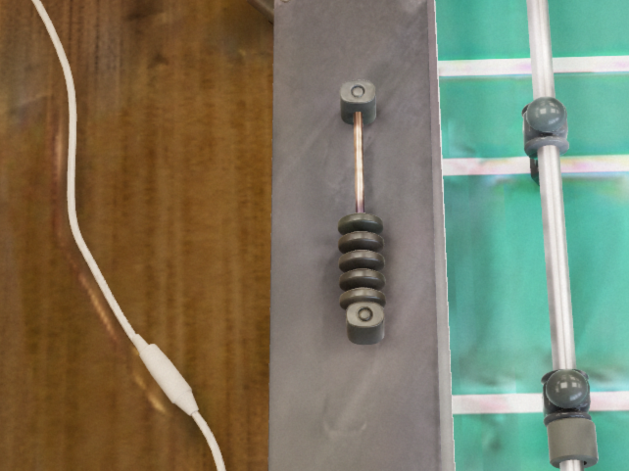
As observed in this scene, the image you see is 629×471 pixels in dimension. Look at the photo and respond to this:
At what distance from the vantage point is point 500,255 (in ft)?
4.117

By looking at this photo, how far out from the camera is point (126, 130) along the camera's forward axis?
215.8 centimetres

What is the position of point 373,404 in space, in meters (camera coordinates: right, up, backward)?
(0.039, -0.111, -1.092)

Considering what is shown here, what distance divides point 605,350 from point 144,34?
1.141m

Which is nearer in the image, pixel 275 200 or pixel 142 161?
pixel 275 200

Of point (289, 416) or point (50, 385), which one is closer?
point (289, 416)

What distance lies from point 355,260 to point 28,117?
3.793ft

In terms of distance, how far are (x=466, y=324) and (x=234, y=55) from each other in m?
1.033

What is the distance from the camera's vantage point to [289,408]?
1.093m

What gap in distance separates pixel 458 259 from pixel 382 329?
17.8cm

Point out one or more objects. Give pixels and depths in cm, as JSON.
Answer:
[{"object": "goalie rod", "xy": [540, 147], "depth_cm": 120.1}, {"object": "score bead", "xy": [351, 295], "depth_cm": 108.8}]

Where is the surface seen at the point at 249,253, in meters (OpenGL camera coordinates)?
(-0.081, -0.022, -2.081)

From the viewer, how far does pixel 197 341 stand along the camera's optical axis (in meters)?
2.036

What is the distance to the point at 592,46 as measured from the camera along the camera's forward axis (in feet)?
4.349

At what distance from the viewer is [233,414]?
1.996 meters

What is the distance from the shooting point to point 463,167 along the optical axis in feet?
4.219

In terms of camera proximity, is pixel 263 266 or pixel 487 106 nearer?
pixel 487 106

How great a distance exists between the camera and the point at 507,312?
1236 mm
